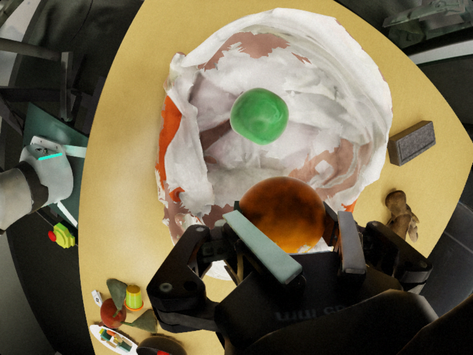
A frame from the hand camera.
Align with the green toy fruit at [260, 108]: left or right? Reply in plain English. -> In the photo, the green toy fruit at [260, 108] is found to the left of the gripper.
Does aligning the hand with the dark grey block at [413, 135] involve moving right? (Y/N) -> Y
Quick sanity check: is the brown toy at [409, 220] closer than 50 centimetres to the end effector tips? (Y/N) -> Y
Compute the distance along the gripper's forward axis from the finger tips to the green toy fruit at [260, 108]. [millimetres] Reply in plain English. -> Counting only the direction the gripper points, the green toy fruit at [260, 108] is ahead of the jaw tips by 81 millimetres.
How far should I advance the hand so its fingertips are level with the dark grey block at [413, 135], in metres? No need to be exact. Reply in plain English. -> The remaining forward travel before the fingers are even with the dark grey block at [413, 135] is 0.13 metres.
